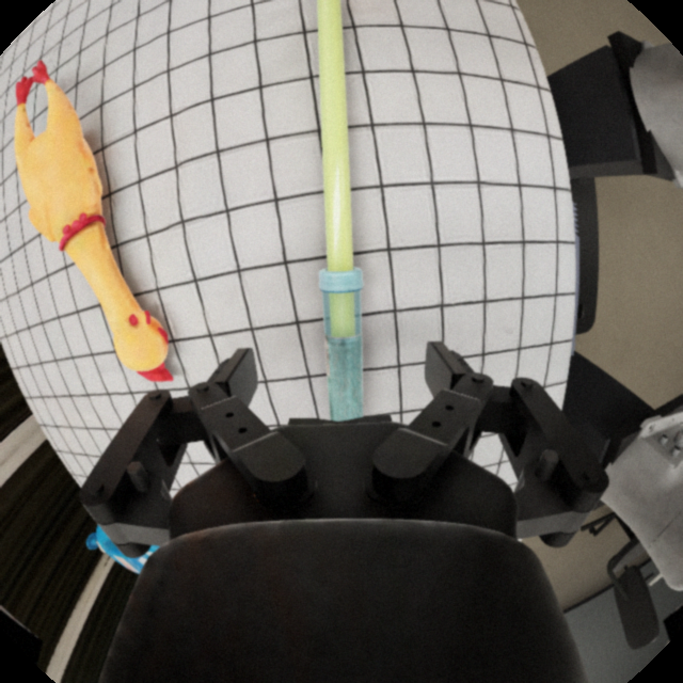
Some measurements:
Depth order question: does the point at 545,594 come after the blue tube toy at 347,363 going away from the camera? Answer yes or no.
No.
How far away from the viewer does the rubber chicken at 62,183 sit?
It's roughly 138 mm from the lens.
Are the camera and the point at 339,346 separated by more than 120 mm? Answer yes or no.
Yes.
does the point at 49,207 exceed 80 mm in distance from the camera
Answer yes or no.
Yes.
